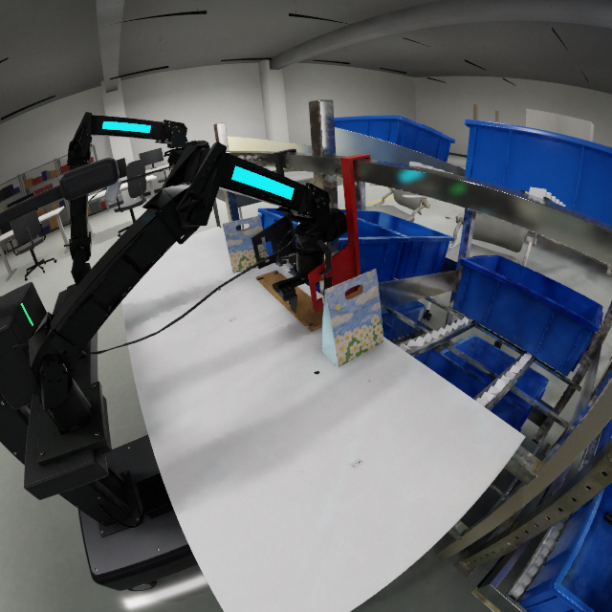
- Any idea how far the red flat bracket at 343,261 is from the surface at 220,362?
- About 32.9 centimetres apart.
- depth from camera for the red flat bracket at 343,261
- Maybe 62.6 centimetres.
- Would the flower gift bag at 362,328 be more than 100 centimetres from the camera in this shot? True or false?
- false
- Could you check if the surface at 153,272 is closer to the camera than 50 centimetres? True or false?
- false
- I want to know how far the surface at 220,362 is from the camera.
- The depth is 61.0 centimetres.
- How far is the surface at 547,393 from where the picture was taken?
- Roughly 125.2 centimetres.
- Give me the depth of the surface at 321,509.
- 34.9 centimetres, roughly.
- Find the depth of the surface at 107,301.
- It's roughly 31.7 centimetres from the lens.
